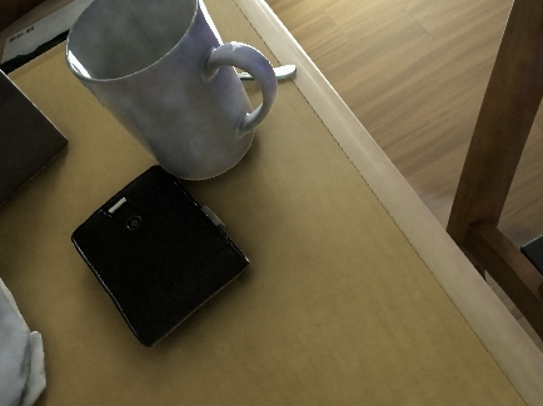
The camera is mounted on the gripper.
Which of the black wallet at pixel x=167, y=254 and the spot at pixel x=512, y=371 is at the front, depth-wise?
The spot at pixel x=512, y=371.
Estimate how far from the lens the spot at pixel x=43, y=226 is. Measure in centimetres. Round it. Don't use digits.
Forty-four centimetres.
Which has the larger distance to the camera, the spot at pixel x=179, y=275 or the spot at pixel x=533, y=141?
The spot at pixel x=533, y=141.
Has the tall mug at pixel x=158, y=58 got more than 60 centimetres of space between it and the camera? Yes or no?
No.
